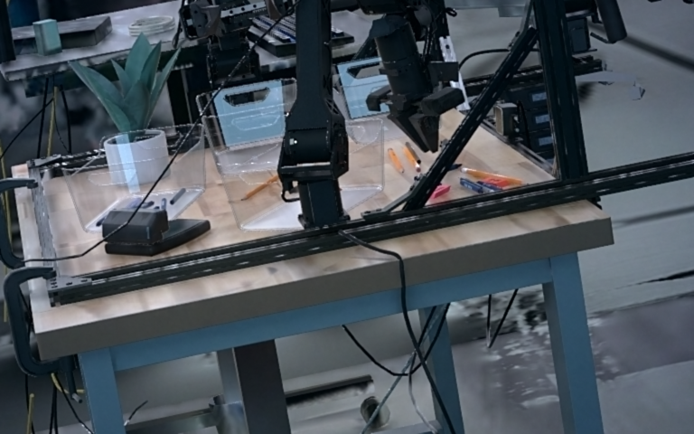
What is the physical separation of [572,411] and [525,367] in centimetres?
225.0

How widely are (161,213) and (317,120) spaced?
11.65 inches

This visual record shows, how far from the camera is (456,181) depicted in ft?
11.171

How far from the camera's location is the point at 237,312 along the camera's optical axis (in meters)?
2.985

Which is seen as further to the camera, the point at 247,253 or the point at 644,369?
the point at 644,369

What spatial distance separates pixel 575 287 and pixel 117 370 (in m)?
0.615

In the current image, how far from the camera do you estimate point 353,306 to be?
303.7 centimetres

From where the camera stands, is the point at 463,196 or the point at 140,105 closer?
the point at 463,196

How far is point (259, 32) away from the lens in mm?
4572

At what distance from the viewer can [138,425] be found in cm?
507.7

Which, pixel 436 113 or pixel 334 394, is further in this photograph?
pixel 334 394

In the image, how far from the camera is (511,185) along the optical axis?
130.54 inches

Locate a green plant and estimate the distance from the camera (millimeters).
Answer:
(141, 78), 3747 millimeters

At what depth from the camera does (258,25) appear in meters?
4.609

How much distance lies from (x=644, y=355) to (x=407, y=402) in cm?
55.6

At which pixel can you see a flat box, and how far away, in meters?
[89,32], 4.381 meters

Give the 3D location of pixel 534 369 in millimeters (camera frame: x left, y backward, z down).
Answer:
(-433, -5332, 351)

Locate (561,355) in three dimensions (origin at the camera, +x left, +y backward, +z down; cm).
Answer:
(-28.9, -311.0, 18.7)

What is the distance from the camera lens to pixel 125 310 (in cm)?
298.4
